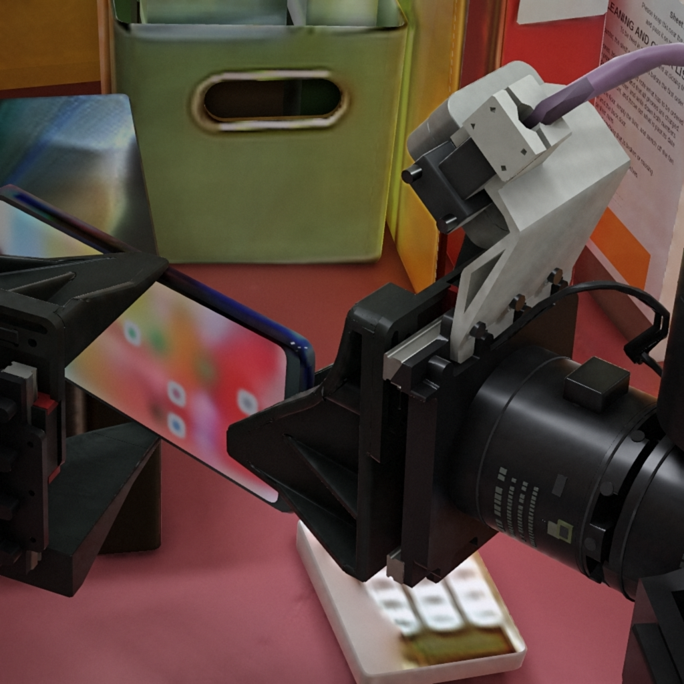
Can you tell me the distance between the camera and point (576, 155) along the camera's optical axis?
50.8cm

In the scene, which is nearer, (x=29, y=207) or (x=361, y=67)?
(x=29, y=207)

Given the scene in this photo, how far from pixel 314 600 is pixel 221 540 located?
0.194 ft

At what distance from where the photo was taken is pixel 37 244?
677mm

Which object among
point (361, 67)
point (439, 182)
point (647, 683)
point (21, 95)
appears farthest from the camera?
point (21, 95)

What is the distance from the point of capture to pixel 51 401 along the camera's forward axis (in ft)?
1.884

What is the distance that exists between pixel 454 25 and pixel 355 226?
6.60 inches

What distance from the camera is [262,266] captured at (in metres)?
1.047

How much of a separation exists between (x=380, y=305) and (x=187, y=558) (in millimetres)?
348

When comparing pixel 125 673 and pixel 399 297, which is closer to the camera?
pixel 399 297

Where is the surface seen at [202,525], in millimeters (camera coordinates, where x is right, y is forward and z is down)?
(-67, 855, 88)

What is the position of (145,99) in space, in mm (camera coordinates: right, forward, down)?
(-109, 988, -135)

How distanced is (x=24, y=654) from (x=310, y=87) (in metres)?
0.381

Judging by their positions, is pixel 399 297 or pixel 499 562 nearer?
pixel 399 297

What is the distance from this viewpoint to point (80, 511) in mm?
637

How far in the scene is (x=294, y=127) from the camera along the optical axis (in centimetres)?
100.3

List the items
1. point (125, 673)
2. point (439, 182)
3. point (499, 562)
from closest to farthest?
point (439, 182), point (125, 673), point (499, 562)

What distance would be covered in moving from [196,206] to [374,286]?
0.373 feet

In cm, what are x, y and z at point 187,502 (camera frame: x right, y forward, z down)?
(-7.6, 86.8, 7.9)

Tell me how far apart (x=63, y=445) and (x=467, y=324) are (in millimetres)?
157

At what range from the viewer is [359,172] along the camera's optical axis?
102.2cm

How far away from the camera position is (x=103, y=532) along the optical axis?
25.28 inches

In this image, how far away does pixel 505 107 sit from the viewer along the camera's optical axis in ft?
1.516
